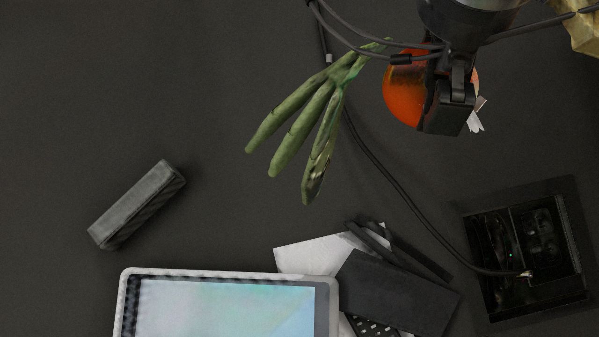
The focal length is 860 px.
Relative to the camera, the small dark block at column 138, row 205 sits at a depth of 102.0 centimeters.
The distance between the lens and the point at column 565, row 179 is 101.7 centimeters.
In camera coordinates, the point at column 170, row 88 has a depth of 110.0 centimeters.
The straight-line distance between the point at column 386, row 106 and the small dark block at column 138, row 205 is 32.5 centimeters.
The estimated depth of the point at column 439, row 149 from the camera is 104.4 centimeters.
